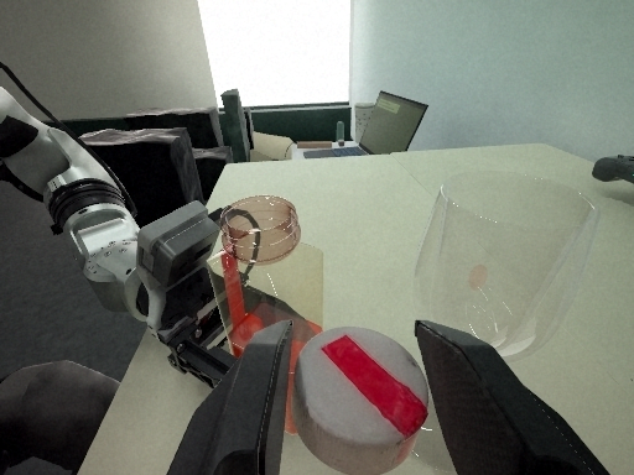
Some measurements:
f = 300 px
Of the pair point [41, 304] and the clear wine glass at [490, 228], the one farther out is point [41, 304].
Straight-line distance, the white bottle cap at [347, 405] to the clear wine glass at [490, 228]: seventy-eight millimetres.
The estimated depth of the white bottle cap at [347, 405] from the camera is seventy-nine millimetres.
